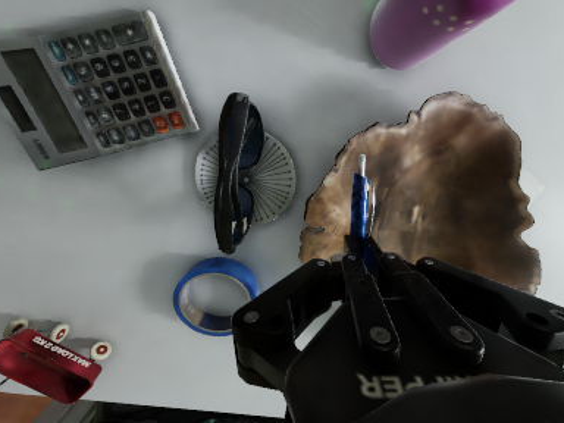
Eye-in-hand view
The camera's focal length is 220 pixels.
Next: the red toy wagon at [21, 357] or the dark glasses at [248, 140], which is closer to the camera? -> dark glasses
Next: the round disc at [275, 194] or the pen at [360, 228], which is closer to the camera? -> pen
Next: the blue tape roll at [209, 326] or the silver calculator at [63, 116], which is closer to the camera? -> silver calculator
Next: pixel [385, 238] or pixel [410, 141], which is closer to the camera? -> pixel [410, 141]
